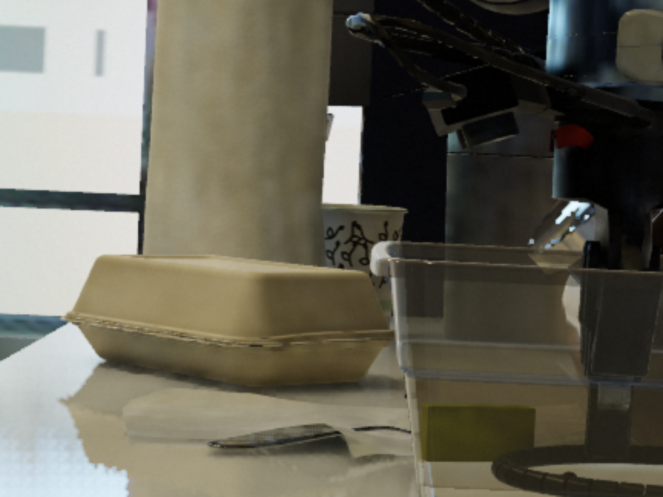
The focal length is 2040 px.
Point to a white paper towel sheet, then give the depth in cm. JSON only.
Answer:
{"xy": [158, 410], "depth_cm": 123.9}

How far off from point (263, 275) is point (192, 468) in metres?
0.367

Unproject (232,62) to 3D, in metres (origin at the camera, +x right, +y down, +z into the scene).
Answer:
(-0.081, -0.153, 1.678)

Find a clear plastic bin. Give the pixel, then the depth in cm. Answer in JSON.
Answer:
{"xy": [488, 342], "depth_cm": 91.6}

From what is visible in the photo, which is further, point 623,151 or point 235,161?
point 235,161

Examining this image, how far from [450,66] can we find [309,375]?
0.685m

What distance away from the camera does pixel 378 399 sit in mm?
1358

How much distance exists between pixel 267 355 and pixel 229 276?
0.062 metres

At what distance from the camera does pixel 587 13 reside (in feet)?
3.189

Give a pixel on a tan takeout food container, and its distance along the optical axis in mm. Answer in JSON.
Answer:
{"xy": [249, 306], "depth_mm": 1379}

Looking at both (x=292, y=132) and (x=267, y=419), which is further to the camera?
(x=292, y=132)

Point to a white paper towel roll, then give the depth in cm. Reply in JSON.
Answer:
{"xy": [269, 149], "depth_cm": 168.6}

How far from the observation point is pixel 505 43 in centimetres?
119.5

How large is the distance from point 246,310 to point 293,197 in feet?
1.102

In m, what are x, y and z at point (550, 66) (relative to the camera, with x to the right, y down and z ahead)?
(0.107, -0.089, 0.996)

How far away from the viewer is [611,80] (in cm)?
96.5

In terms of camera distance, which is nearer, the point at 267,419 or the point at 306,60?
the point at 267,419

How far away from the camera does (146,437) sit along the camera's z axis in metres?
1.136

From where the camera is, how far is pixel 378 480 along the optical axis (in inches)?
40.09

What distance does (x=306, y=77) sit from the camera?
1701 millimetres

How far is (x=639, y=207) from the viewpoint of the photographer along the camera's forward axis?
0.969m
